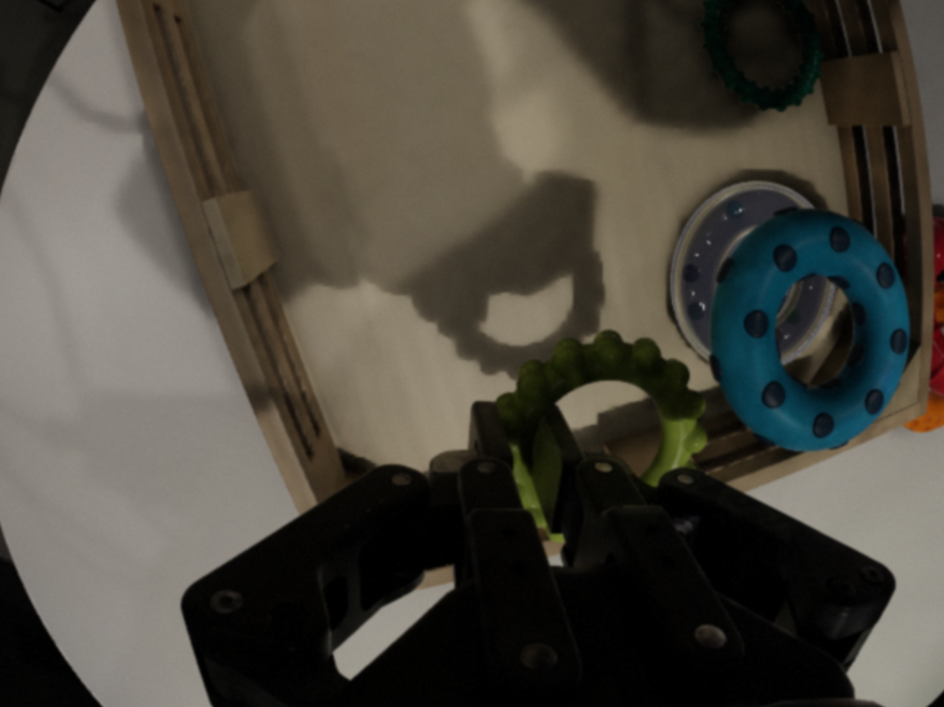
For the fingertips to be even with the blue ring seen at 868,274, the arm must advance 0.024 m.
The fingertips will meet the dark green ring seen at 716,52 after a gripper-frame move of 0.092 m to the right, 0.130 m up and 0.066 m forward.
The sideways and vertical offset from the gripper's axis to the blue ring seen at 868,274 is 0.147 m to the right and 0.049 m up.
